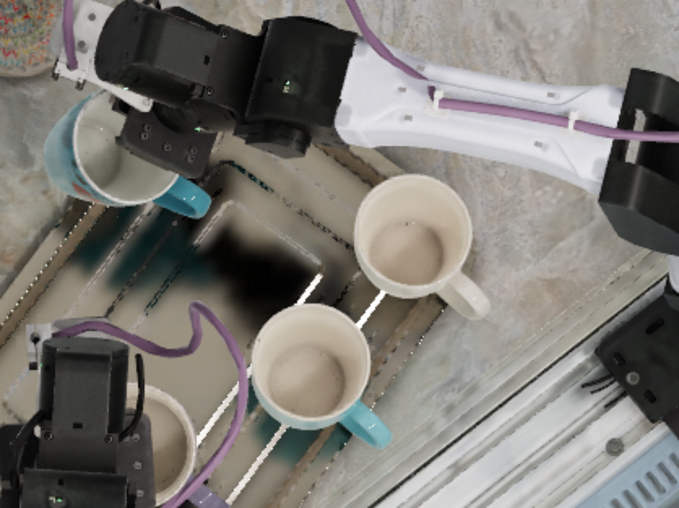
Give me the depth of the white cup at pixel (431, 254). In centimeters, please.
341
Give me the depth of the spot at (673, 346). In centimeters, please.
340
Give me the depth of the spot at (458, 424). In centimeters, please.
341
Give me the depth of the spot at (566, 279). In centimeters, please.
342
